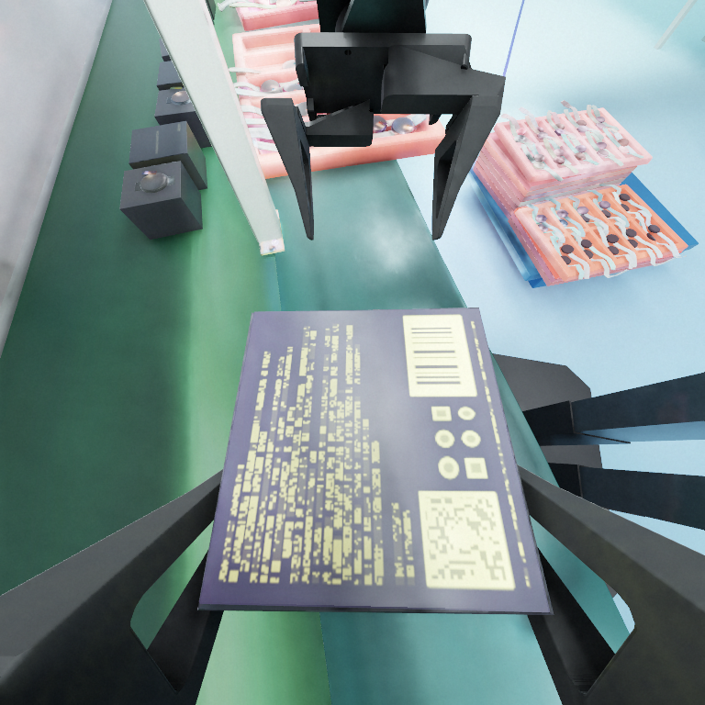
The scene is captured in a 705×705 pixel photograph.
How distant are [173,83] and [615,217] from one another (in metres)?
1.542

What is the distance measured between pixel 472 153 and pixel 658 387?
0.332 metres

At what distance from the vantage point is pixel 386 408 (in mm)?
83

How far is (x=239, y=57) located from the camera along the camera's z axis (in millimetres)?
588

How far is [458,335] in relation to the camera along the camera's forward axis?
9.3 centimetres

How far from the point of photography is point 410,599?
0.209 feet

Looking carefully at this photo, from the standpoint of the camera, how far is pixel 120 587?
0.049 m

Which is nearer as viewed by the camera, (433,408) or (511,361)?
(433,408)

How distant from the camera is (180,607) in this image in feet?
0.249

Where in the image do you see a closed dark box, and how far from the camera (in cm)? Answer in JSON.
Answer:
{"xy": [342, 477], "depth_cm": 7.5}

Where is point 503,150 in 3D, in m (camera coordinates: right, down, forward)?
(0.669, -0.897, 1.101)

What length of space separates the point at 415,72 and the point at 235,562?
241 mm

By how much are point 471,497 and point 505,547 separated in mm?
14

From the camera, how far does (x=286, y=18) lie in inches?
27.44

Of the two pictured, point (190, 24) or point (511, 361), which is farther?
point (511, 361)

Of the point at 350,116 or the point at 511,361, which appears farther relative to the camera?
the point at 511,361

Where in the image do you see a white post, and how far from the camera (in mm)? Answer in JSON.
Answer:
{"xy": [203, 84], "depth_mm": 236}

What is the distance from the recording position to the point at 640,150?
1048 mm

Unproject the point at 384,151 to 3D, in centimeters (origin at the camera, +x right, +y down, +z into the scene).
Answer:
(6.0, -37.9, 46.7)
